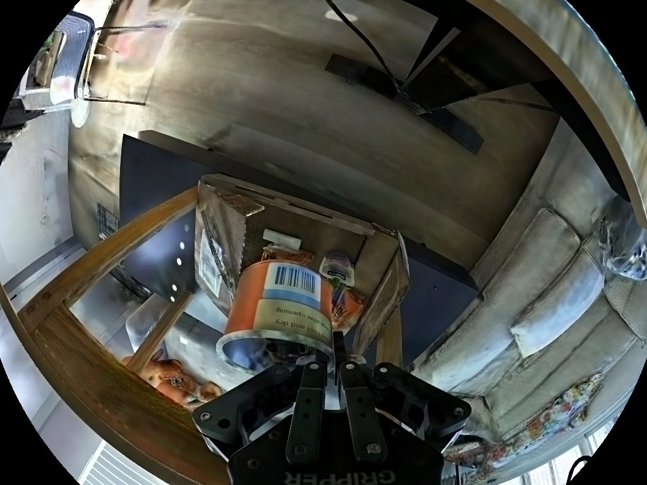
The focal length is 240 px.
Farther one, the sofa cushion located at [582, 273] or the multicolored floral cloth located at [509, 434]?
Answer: Farther: the multicolored floral cloth
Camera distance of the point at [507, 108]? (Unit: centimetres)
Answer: Estimated at 67.3 centimetres.
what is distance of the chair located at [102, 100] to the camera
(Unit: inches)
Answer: Roughly 24.5 inches from the viewpoint.
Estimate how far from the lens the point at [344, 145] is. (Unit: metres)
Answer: Estimated at 0.884 metres.
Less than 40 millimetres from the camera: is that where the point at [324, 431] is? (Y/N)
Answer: N
